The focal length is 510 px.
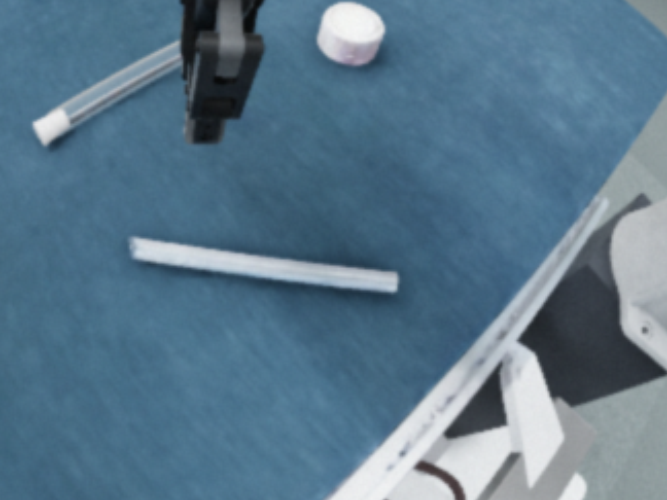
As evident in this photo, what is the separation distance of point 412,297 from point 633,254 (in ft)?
0.691

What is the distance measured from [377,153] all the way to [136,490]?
31.3 centimetres

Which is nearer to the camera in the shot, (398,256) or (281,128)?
(398,256)

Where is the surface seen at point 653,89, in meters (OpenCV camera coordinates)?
(0.431, -0.211, 0.565)

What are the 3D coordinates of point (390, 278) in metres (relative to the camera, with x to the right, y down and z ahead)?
(0.039, 0.020, 0.353)

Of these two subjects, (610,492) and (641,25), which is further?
(610,492)

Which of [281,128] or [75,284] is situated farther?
[281,128]

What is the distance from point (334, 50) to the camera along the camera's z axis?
17.38 inches

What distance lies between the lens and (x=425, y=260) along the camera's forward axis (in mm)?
382

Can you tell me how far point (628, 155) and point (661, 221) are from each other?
4.881ft

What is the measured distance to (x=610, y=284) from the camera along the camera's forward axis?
41.1 cm

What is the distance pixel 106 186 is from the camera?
1.159 feet

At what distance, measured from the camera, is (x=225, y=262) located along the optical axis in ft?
1.097

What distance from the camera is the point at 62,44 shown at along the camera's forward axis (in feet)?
1.311

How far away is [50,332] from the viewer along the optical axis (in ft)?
0.989

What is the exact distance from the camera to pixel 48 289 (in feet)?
1.026

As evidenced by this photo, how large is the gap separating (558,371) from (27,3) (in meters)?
0.697

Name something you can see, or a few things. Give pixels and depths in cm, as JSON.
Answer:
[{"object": "whitish tube", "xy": [297, 272], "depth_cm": 34.2}, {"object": "white round lid", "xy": [342, 36], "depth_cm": 42.6}]
